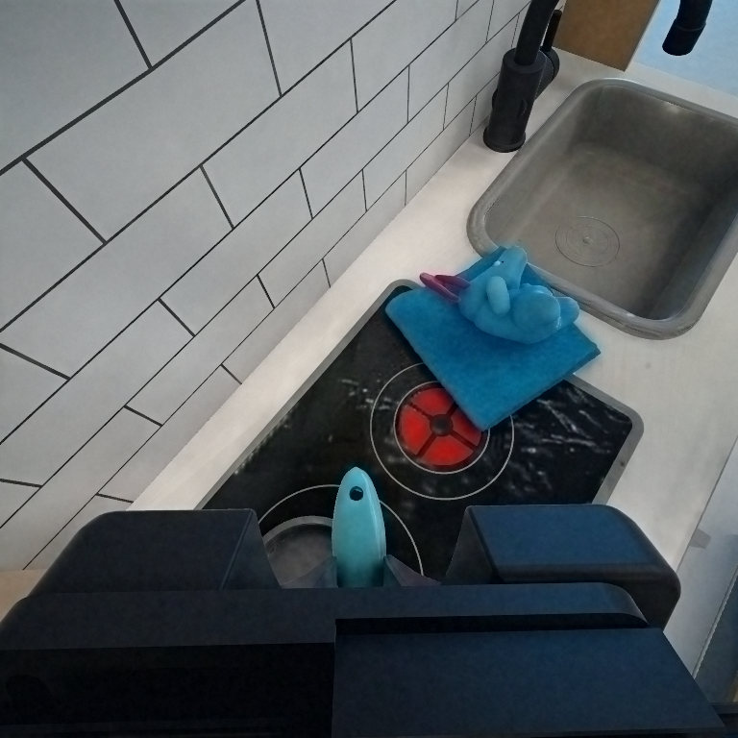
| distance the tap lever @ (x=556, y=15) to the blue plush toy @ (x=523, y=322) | 10 inches |
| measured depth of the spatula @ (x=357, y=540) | 6 inches |
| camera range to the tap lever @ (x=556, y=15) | 12 inches |
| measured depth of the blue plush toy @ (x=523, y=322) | 10 inches |
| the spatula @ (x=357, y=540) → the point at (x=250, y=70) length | 7 inches |
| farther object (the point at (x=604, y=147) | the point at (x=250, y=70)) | the point at (x=604, y=147) |
